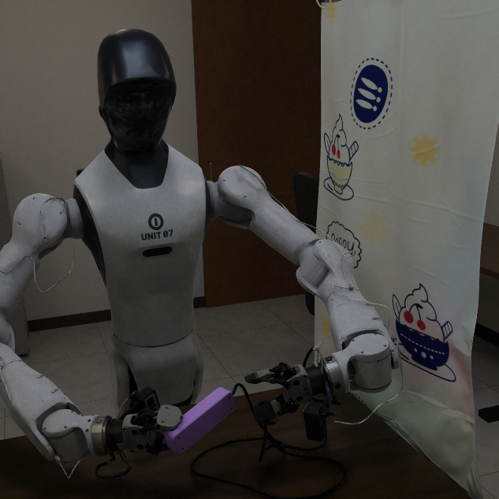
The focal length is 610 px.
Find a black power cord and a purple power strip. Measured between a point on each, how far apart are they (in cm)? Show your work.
Black power cord: pixel (273, 440), depth: about 129.6 cm
Purple power strip: pixel (184, 433), depth: about 114.6 cm
Difference across the image: about 19.0 cm
Depth difference = 129.6 - 114.6 = 15.0 cm
Straight-line distance = sqrt(difference across the image^2 + depth difference^2) = sqrt(19.0^2 + 15.0^2) = 24.2 cm
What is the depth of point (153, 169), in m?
1.383
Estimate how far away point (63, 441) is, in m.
1.190
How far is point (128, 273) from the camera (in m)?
1.426
